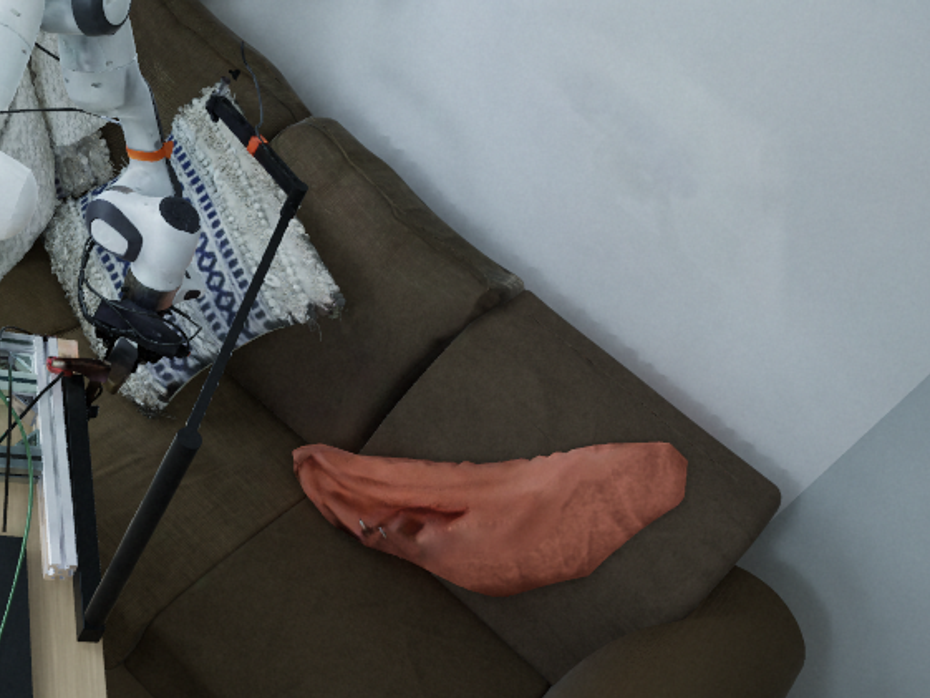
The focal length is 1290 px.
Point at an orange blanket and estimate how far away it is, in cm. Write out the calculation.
Position in the image: (426, 508)
Edge pixels: (330, 521), (654, 519)
Size in the image = √((654 - 330)² + (521 - 519)²) = 324 px
Real size ≈ 57.0 cm
Distance from the camera = focal length × real size / size in the image = 1290 × 57.0 / 324 = 226.9 cm
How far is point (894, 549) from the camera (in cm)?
234.0
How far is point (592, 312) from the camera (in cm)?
251.9
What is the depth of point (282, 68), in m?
2.735
